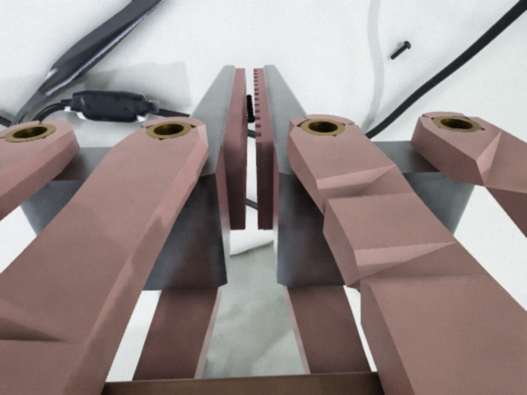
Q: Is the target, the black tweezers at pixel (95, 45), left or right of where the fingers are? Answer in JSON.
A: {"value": "left"}
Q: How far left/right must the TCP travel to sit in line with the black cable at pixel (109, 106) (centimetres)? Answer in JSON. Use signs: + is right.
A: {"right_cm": -6.5}
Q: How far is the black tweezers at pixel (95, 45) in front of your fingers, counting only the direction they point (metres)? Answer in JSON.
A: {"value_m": 0.046}
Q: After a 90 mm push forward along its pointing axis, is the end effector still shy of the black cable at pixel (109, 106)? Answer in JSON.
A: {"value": false}
